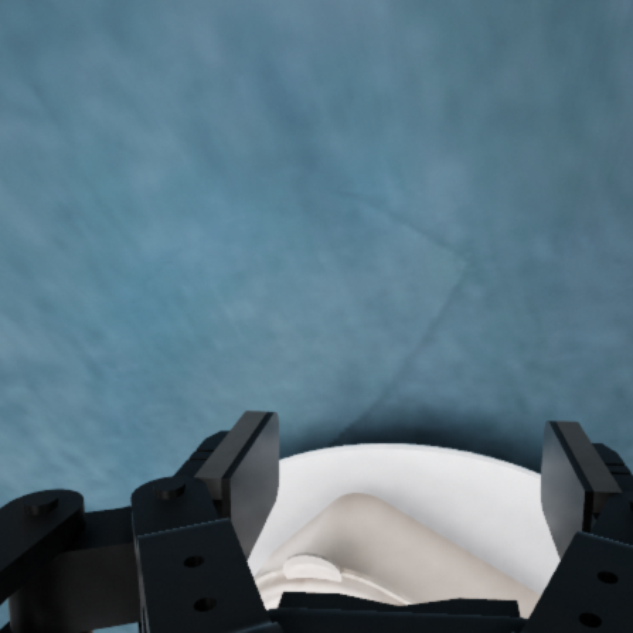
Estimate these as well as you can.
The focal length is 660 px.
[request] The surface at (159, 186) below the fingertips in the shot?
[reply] No.
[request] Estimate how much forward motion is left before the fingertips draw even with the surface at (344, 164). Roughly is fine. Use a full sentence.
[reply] Measured along the approach axis, the fingertips are short of the surface at (344, 164) by 5 cm.
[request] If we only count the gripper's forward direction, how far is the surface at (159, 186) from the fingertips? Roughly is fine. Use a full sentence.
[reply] Moving straight along its axis, the tool tip reaches the level of the surface at (159, 186) after 6 cm.
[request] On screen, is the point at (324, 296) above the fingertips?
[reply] Yes.
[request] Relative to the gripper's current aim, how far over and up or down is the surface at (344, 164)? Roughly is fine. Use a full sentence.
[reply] Pointing the fingers straight at the surface at (344, 164) calls for a shift of 2 cm to the left and 7 cm up.
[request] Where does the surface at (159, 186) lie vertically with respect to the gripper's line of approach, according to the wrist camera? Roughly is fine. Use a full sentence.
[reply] In the wrist view, the vertical jog that puts the tool tip in line with the surface at (159, 186) is 6 cm up.
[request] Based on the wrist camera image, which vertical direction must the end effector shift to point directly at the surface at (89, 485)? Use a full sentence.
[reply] To face the surface at (89, 485) head-on, the arm should shift in its camera frame down.
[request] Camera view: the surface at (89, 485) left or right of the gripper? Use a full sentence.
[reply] In the photo, the surface at (89, 485) is found to the left of the gripper.
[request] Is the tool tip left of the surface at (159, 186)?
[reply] no
